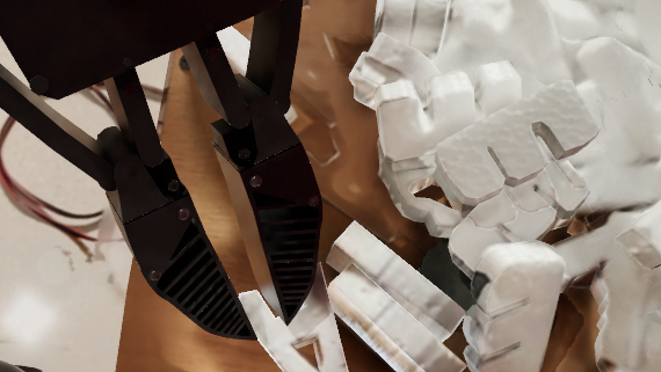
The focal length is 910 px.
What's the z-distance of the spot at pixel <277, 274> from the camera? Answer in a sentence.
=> The camera is separated from the spot at pixel <277, 274> by 30.1 cm.
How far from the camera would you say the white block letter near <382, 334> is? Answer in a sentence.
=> The camera's distance to the white block letter near <382, 334> comes out to 36.5 cm.
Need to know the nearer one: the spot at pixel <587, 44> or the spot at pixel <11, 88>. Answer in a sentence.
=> Between the spot at pixel <587, 44> and the spot at pixel <11, 88>, the lens is nearest to the spot at pixel <11, 88>.
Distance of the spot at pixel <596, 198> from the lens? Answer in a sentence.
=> From the look of it, the spot at pixel <596, 198> is 38.8 cm from the camera.
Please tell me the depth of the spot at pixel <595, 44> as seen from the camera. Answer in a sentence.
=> Along the camera's viewing axis, the spot at pixel <595, 44> is 38.1 cm out.
